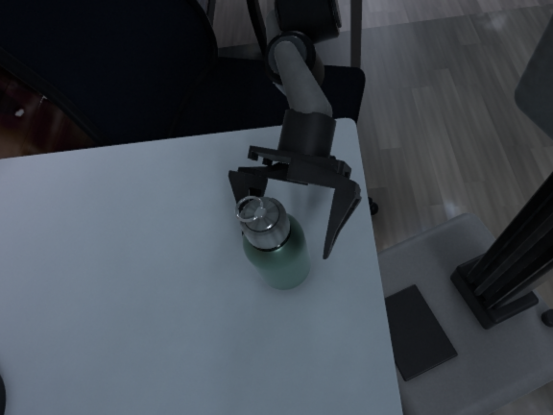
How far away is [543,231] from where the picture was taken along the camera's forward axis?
0.519m

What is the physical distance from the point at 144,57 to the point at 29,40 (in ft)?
0.808

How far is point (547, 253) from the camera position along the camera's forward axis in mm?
528

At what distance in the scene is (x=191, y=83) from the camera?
1.030 m

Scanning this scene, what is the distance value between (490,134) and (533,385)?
952 millimetres

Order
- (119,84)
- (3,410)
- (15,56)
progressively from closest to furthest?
(3,410) → (15,56) → (119,84)

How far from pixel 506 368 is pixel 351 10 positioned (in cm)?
111.8

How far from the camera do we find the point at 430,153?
1379 millimetres

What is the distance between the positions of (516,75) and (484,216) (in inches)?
29.62

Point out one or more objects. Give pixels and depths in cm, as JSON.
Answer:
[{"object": "bottle cap", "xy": [255, 221], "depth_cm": 32.7}]

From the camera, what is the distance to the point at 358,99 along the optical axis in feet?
3.034

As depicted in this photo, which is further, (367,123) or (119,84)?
(367,123)

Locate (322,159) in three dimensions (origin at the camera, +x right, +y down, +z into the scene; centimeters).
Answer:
(4.6, -4.7, 34.8)

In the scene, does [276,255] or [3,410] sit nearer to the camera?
[276,255]

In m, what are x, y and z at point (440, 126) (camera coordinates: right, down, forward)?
(0.685, -0.339, 1.433)

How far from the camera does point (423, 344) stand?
2.849ft

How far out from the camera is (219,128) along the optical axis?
94.1 centimetres

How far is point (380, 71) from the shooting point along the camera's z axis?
164.8 cm
